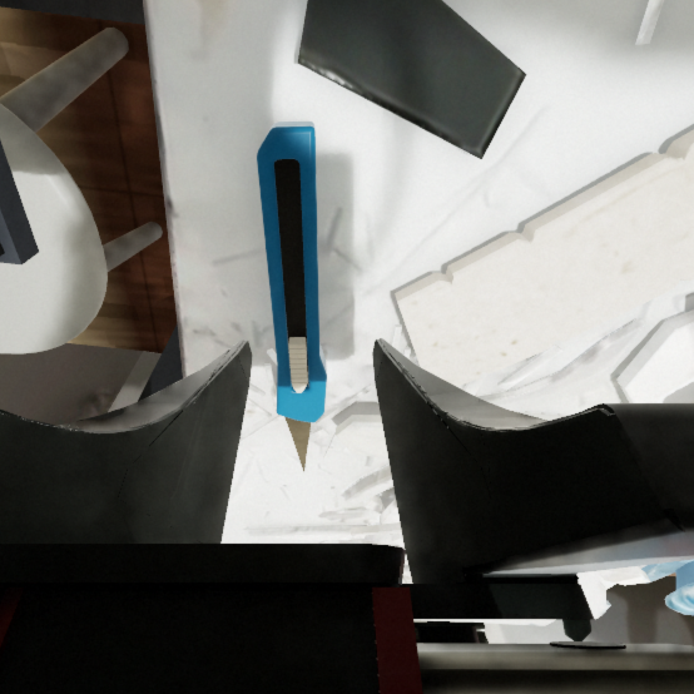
**Question:** What is the distance between the camera and point 149,515? (in inches) Digits only.
**Answer:** 2.7

**Question:** What is the distance between the camera and point 445,674? (in inches) Digits only.
**Answer:** 1.2

**Question:** What is the distance between the camera and point 664,288? (in inches) Digits only.
**Answer:** 6.6

**Question:** What is the distance between the camera and the long beige foam offcut at 466,307? (in inches) Digits only.
**Answer:** 6.6

**Question:** What is the distance between the camera and the blue utility knife at 296,358? (in inches) Digits only.
**Answer:** 6.8

**Question:** What is the distance between the camera and point 618,512? (in inches) Digits only.
**Answer:** 1.5

